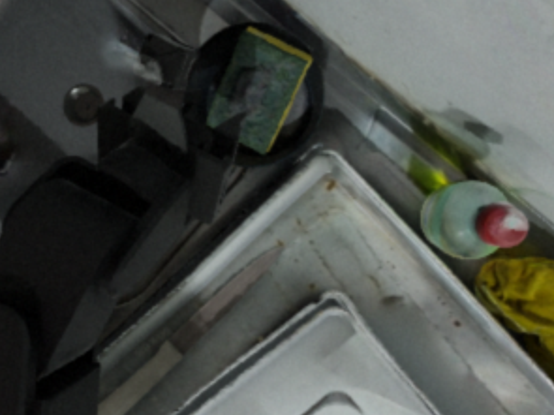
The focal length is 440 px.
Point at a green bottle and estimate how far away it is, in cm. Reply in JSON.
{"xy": [438, 220], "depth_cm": 36.2}
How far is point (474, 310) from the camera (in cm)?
45.1
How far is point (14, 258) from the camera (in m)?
0.241
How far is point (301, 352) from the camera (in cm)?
46.7
